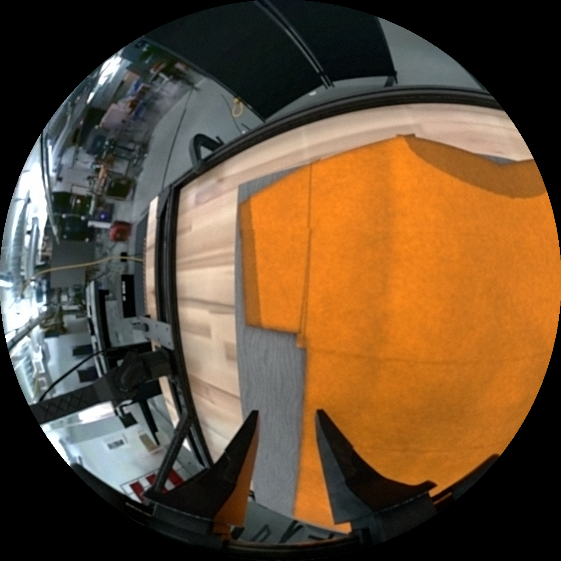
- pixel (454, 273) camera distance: 2.9 inches
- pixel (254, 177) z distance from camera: 9.6 inches
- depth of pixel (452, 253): 3.0 inches
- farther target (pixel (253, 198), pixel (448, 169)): pixel (253, 198)
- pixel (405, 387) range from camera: 3.4 inches
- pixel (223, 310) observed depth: 10.7 inches
